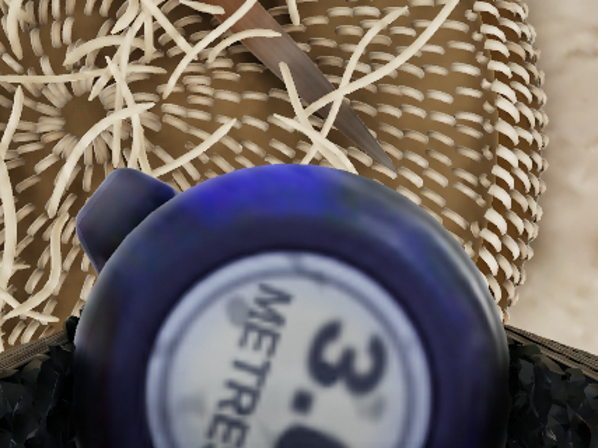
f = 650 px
What's the distance to the spot at (x=390, y=42) from the camera position?
(A) 17 centimetres
(B) 5 centimetres
(C) 9 centimetres
(D) 2 centimetres
-> A
Is distance camera to the spot at (x=413, y=356) smaller than 20 centimetres?
(A) No
(B) Yes
-> B
So how far away from us is the spot at (x=350, y=14) in this picture?
(A) 17 centimetres
(B) 4 centimetres
(C) 8 centimetres
(D) 37 centimetres
-> A
Find the distance between the spot at (x=322, y=207) and the spot at (x=413, y=356). No need to be exact.
-> 2 centimetres
From this vantage point, how far off is the spot at (x=199, y=381)?
(A) 13 centimetres
(B) 8 centimetres
-> B
I want to know how far the spot at (x=263, y=361) is from the camera.
(A) 4 centimetres
(B) 8 centimetres
(C) 13 centimetres
-> B
Depth reading at the spot at (x=322, y=207)?
(A) 30 centimetres
(B) 8 centimetres
(C) 15 centimetres
-> B
Could you estimate how far the spot at (x=349, y=6) is from the camera?
(A) 25 centimetres
(B) 17 centimetres
-> B
